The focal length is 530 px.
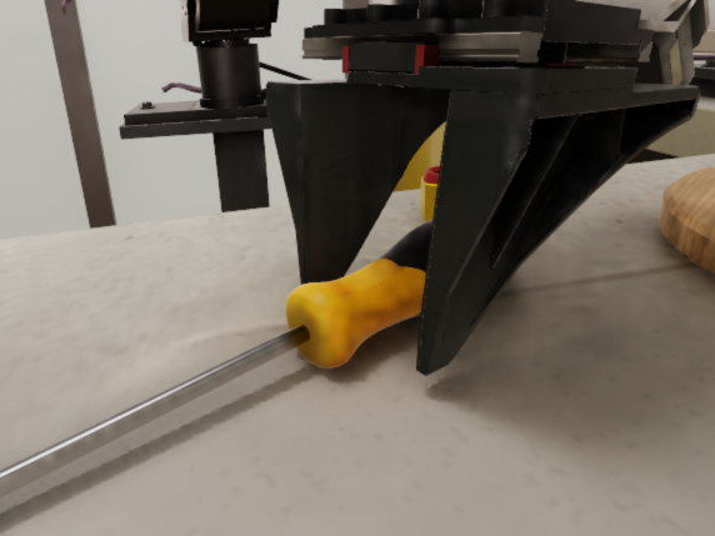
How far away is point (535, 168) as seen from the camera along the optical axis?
0.456ft

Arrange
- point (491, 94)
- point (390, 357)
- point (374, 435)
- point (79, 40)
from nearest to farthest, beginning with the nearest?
point (491, 94)
point (374, 435)
point (390, 357)
point (79, 40)

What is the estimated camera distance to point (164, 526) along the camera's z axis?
0.119m

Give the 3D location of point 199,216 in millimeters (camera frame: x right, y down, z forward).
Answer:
(-93, -31, 296)

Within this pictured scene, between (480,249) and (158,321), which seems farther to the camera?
(158,321)

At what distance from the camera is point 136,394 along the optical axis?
6.20 inches

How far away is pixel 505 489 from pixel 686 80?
0.596 feet

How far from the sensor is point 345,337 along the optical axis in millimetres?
160

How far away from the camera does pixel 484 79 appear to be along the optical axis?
0.117 meters

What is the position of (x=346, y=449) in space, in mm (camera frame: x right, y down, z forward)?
(-4, 45, 140)

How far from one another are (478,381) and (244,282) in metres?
0.104

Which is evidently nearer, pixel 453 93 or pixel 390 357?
pixel 453 93

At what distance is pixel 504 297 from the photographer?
0.688ft

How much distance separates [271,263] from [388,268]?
0.078 meters

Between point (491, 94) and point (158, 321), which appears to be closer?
point (491, 94)

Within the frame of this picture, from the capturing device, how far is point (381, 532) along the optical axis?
12.0cm

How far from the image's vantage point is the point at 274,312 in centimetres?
20.0

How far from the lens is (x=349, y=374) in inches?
6.58

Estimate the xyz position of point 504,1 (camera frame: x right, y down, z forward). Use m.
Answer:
(0.033, -0.062, 0.120)

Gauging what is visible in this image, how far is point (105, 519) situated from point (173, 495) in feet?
0.049

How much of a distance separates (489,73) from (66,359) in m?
0.157

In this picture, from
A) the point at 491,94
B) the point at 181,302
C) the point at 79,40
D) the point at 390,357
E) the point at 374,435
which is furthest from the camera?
the point at 79,40

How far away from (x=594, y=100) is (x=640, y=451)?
3.39 inches
